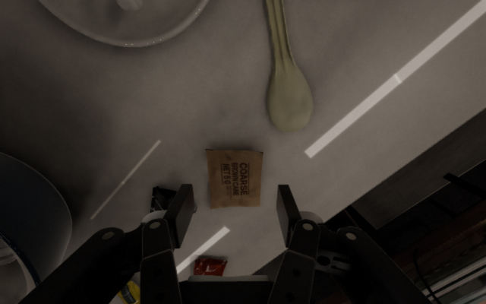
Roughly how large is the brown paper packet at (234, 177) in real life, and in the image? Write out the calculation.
Real size ≈ 4.7 cm
Opposite edges: (208, 179), (261, 176)
Size in pixels = √((261 - 208)² + (179 - 176)²) = 53 px
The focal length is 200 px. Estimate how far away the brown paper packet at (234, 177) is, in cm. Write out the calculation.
Distance = focal length × real size / size in pixels = 200 × 4.7 / 53 = 17.7 cm
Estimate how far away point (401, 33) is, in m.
0.139
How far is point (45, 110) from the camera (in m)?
0.155
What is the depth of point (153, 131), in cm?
16.3
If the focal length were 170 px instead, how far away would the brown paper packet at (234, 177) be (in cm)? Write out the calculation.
Distance = focal length × real size / size in pixels = 170 × 4.7 / 53 = 15.1 cm
